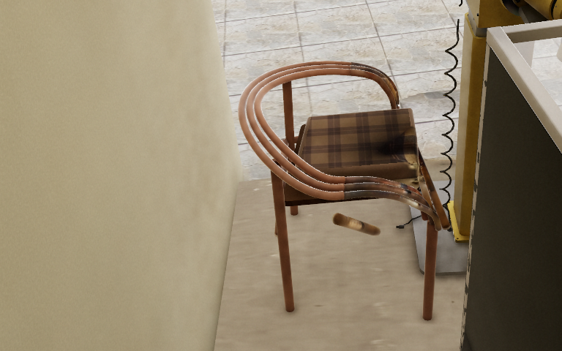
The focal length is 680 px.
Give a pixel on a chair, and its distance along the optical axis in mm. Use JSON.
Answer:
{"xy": [287, 194], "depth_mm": 1981}

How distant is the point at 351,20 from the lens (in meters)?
3.746

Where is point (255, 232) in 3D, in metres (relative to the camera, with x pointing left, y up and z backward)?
(0.088, -0.199, -2.371)

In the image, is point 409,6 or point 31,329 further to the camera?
point 409,6

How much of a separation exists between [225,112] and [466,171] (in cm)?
86.4

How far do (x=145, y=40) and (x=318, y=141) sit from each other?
751 mm

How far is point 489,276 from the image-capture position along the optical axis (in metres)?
1.439

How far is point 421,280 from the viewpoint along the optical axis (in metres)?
2.114

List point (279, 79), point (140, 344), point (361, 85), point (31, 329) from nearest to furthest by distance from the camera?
point (31, 329), point (140, 344), point (279, 79), point (361, 85)

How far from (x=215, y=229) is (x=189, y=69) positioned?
0.518 m

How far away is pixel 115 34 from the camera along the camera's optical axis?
50.94 inches

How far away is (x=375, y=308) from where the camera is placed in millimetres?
2047

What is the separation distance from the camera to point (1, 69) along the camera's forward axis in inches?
33.78

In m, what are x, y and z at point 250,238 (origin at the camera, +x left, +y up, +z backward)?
(0.105, -0.219, -2.347)

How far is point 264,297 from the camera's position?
6.987ft

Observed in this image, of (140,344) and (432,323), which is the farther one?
(432,323)

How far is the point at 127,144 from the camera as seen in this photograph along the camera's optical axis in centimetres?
132.9

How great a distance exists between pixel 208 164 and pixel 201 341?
53.7cm
